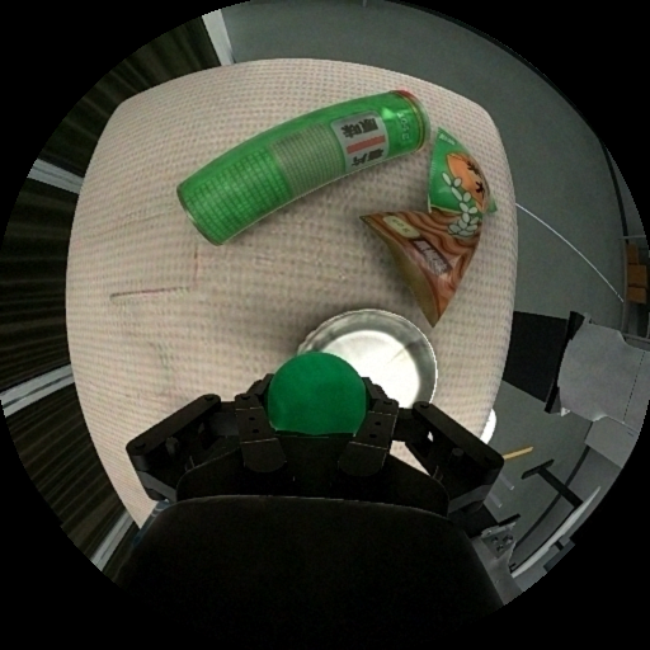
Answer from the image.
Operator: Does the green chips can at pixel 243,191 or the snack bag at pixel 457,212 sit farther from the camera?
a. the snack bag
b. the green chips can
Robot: a. the snack bag
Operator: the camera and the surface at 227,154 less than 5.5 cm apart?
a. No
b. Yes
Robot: a. No
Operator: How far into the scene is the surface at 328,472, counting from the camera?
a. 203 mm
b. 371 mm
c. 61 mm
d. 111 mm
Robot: c. 61 mm
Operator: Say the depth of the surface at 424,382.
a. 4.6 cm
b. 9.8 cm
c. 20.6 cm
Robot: c. 20.6 cm
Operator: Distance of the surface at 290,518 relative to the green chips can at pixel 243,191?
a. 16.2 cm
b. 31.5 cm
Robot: a. 16.2 cm
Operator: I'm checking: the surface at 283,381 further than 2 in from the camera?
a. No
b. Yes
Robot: b. Yes
